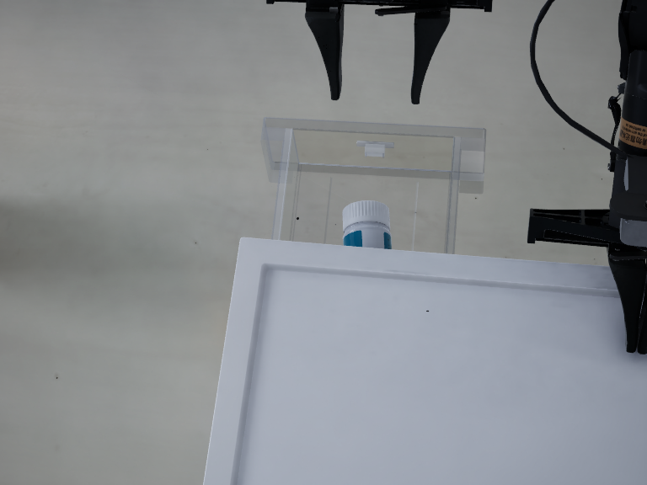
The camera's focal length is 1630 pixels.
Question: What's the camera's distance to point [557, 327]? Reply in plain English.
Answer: The camera is 44.9 inches from point [557, 327].

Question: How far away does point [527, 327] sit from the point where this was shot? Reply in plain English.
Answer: Roughly 45.0 inches from the viewpoint.

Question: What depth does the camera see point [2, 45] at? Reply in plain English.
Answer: The camera is 60.9 inches from point [2, 45].

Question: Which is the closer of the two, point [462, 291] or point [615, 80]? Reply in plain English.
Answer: That would be point [462, 291].

